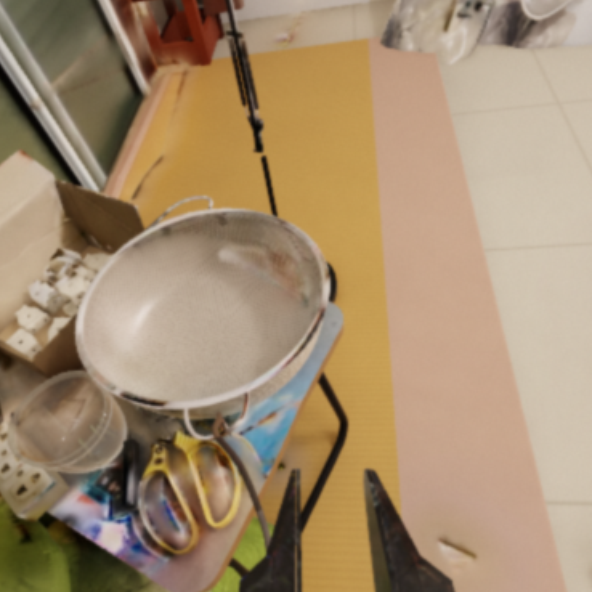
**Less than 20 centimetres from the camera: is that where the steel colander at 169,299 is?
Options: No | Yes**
No

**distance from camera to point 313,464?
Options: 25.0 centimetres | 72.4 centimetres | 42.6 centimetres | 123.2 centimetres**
72.4 centimetres

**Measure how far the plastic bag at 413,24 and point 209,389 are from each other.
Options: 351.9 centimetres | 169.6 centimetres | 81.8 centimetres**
169.6 centimetres

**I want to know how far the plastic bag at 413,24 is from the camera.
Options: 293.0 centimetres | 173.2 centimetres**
173.2 centimetres

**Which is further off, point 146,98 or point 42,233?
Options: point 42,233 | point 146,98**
point 146,98

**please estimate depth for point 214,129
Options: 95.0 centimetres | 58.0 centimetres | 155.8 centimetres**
155.8 centimetres

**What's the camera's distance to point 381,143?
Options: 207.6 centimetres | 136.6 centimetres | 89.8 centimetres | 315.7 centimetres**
136.6 centimetres

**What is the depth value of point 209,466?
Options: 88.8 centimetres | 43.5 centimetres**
43.5 centimetres

